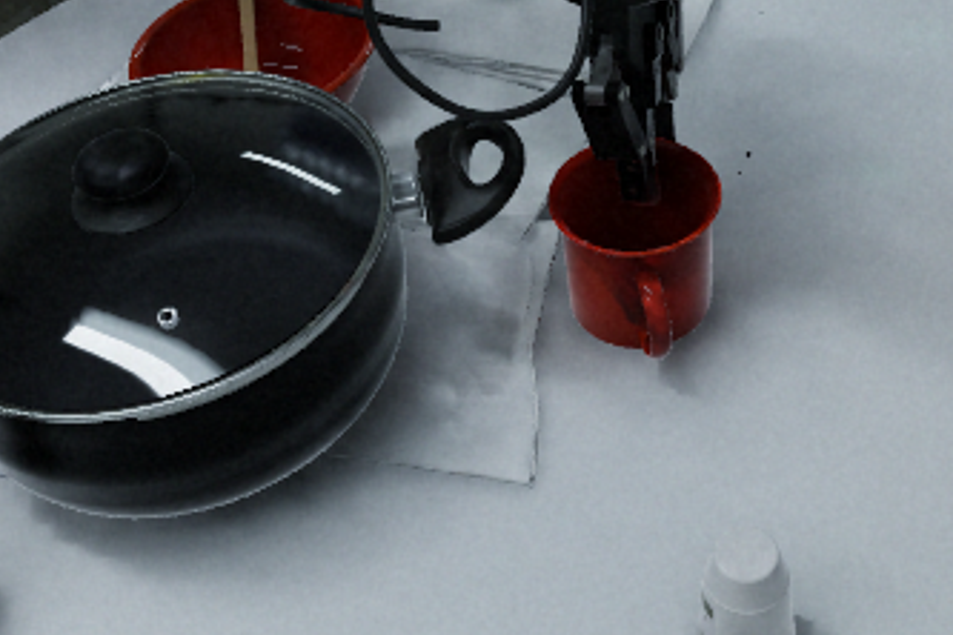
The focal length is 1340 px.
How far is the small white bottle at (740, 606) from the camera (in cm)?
56.0
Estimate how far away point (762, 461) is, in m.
0.666
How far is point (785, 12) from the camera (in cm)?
93.7
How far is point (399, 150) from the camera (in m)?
0.851
